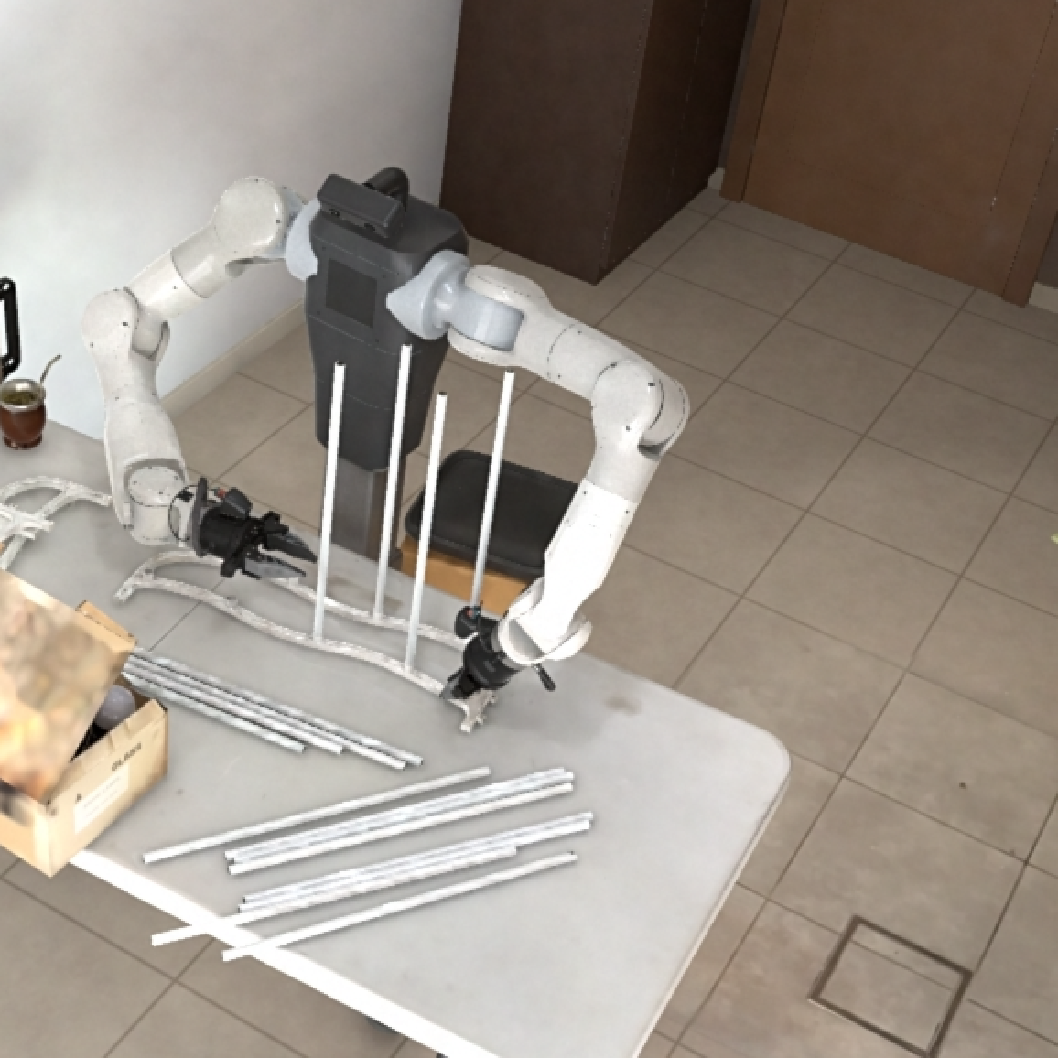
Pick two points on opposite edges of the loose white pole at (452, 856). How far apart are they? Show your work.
Physical span ≈ 49.2 cm
Opposite edges: (238, 910), (589, 823)
Span in the image = √((589 − 238)² + (910 − 823)²) = 362 px
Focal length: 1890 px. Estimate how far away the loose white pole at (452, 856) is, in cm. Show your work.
Distance from the camera = focal length × physical span ÷ span in the image = 1890 × 49.2 ÷ 362 = 256.9 cm
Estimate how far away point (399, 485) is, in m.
3.03
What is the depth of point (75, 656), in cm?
235.0
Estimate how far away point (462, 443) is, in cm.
444.2
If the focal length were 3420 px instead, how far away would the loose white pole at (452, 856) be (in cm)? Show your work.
Distance from the camera = focal length × physical span ÷ span in the image = 3420 × 49.2 ÷ 362 = 464.8 cm
